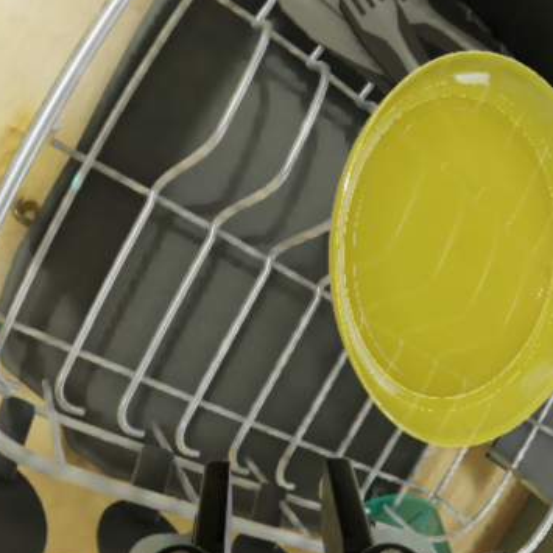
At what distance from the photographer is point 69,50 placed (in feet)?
0.825

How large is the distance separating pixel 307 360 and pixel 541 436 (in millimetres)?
153

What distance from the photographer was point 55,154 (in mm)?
259

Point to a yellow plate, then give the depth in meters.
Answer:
(491,273), 0.285 meters

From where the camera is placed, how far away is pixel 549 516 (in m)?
0.290

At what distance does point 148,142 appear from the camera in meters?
0.265

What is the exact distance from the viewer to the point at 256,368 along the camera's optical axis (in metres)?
0.312

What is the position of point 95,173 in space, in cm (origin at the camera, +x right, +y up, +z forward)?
(-8.1, 4.8, 25.7)

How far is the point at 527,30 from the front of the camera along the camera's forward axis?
26.9 cm

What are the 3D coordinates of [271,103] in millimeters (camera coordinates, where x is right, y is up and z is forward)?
(-2, 87, 287)

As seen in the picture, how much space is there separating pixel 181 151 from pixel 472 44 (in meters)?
0.163

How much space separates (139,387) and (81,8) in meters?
0.189

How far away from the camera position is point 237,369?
1.009 feet

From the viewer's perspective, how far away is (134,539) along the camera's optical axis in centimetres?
19.0
